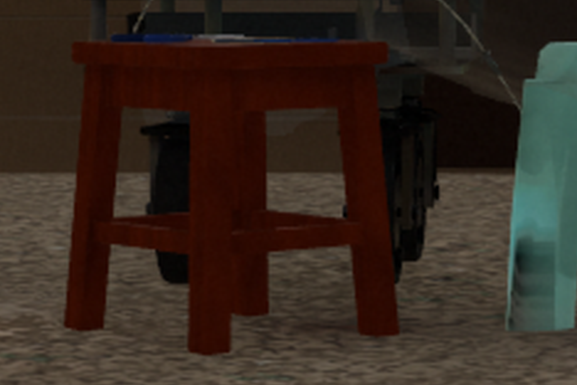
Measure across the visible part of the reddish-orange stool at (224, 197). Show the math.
Physical size ≈ 35.7 cm
Endpoints: (73, 197), (387, 197)
Size in pixels = 387 - 73 = 314 px
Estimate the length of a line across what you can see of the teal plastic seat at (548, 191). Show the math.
Physical size ≈ 26.9 cm
Endpoints: (538, 330), (556, 91)
Size in pixels = sqrt((556 - 538)^2 + (330 - 91)^2) = 240 px
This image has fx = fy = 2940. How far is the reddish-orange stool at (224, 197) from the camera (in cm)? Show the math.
Distance from the camera = focal length * physical size / size in pixels = 2940 * 35.7 / 314 = 334.3 cm
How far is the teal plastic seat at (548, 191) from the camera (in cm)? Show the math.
Distance from the camera = focal length * physical size / size in pixels = 2940 * 26.9 / 240 = 329.5 cm
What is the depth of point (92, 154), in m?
3.332
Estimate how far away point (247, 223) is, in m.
3.485
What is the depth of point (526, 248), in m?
3.309
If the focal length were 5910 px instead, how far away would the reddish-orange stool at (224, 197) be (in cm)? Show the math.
Distance from the camera = focal length * physical size / size in pixels = 5910 * 35.7 / 314 = 671.9 cm
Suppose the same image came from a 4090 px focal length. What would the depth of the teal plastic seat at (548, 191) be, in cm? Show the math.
Distance from the camera = focal length * physical size / size in pixels = 4090 * 26.9 / 240 = 458.4 cm
